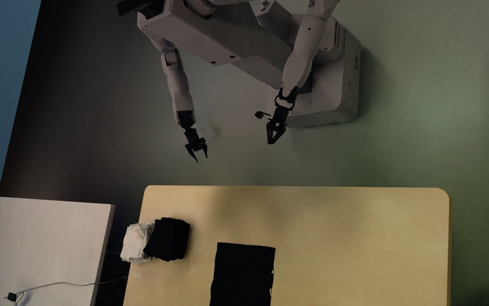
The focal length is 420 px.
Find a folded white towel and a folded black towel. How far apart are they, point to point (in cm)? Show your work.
Folded white towel: pixel (140, 239), depth ≈ 204.6 cm
Folded black towel: pixel (166, 238), depth ≈ 191.3 cm
Offset across the image ≈ 15.6 cm
Depth offset = 204.6 − 191.3 = 13.3 cm
Total distance = √(offset across the image² + depth offset²) = √(15.6² + 13.3²) = 20.5 cm
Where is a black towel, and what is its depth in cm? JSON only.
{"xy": [253, 277], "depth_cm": 166.5}
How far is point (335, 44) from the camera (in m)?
2.201
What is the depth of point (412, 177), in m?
2.104
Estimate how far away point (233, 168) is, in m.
2.917
